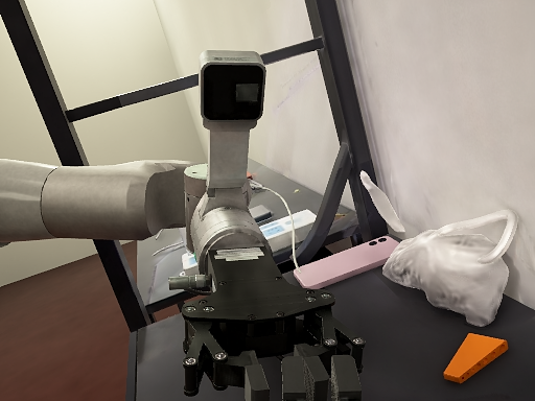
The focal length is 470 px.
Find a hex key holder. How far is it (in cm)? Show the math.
Pixel: (469, 361)
Endpoints: (463, 342), (481, 368)
Span in pixels = sqrt((481 - 463)^2 + (368 - 342)^2) = 32 px
Actual span ≈ 2.8 cm
Depth = focal length * actual span / span in pixels = 470 * 2.8 / 32 = 41.1 cm
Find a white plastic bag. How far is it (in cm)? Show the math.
Pixel: (471, 278)
Endpoints: (432, 305), (476, 218)
Span in pixels = sqrt((476 - 432)^2 + (305 - 218)^2) = 97 px
Actual span ≈ 9.9 cm
Depth = focal length * actual span / span in pixels = 470 * 9.9 / 97 = 48.0 cm
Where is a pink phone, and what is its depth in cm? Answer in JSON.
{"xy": [325, 275], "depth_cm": 62.8}
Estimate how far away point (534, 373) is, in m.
0.38
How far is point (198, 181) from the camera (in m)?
0.42
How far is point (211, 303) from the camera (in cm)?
26.9
